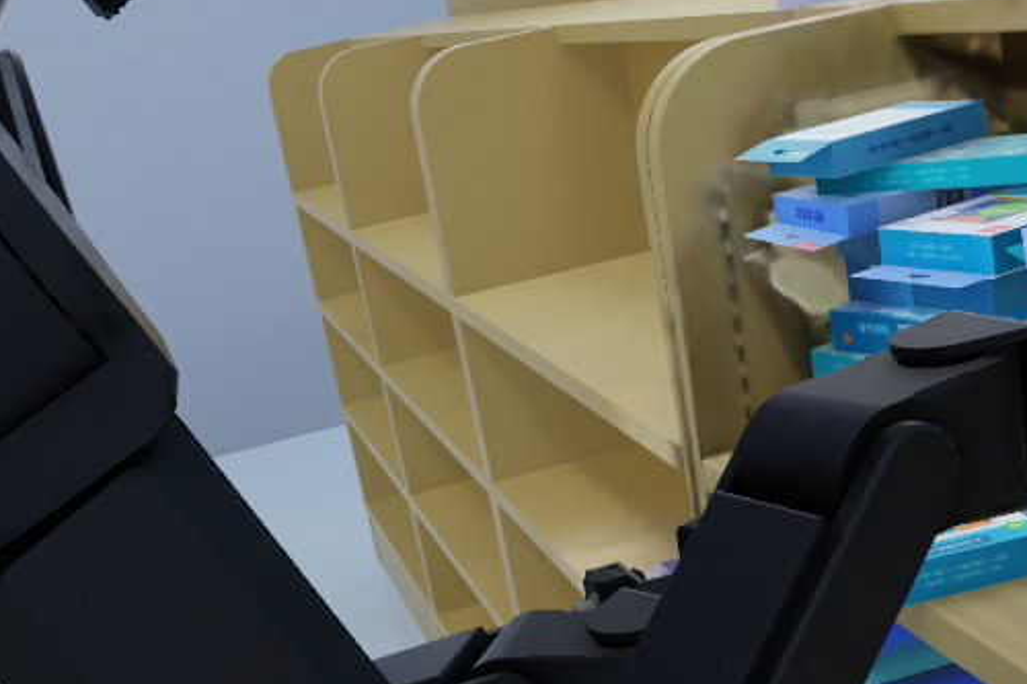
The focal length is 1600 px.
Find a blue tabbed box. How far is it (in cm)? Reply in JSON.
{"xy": [964, 120], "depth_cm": 113.0}
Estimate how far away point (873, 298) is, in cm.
119.9
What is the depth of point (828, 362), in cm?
121.8
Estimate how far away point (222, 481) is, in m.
0.486
